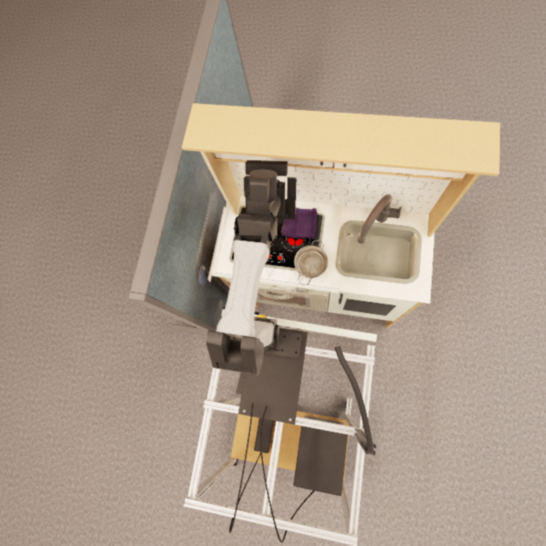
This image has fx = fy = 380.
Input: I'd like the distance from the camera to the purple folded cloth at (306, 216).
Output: 3.9 ft
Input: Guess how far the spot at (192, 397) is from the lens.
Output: 5.7 ft
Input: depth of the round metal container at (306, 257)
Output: 3.8 ft
